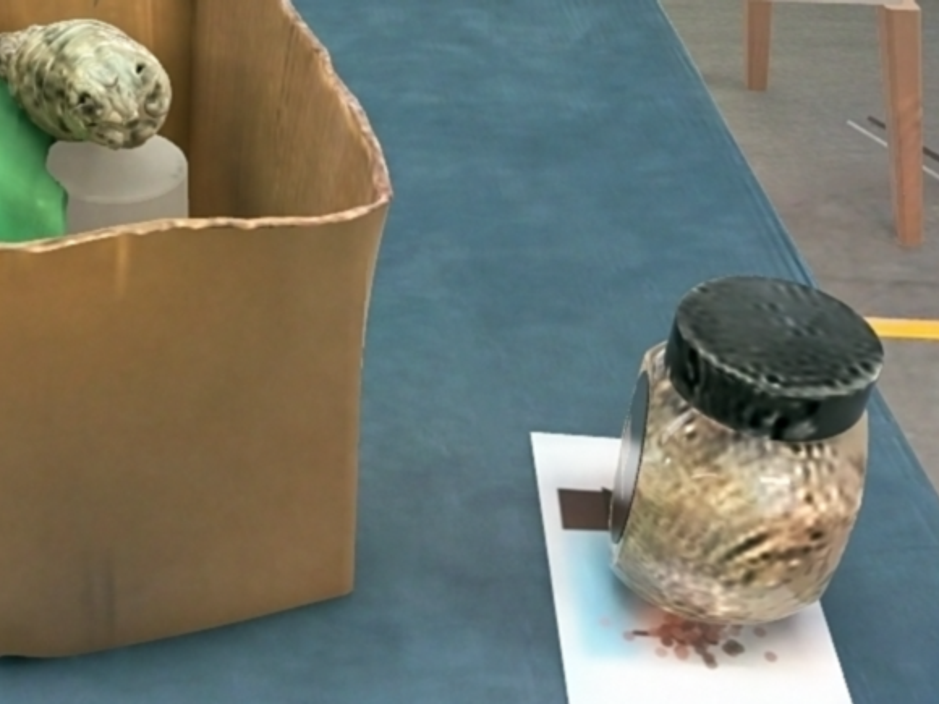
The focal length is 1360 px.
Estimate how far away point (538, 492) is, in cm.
50.7
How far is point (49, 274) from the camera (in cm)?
33.5
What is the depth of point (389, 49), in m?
0.780
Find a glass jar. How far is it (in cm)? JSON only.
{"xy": [732, 512], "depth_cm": 41.2}
